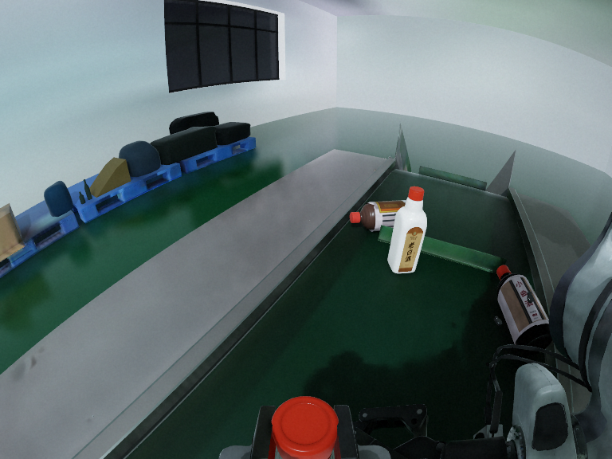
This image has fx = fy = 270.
The straight-line distance between the gripper tips and the white bottle at (x=409, y=227) is 44 centimetres.
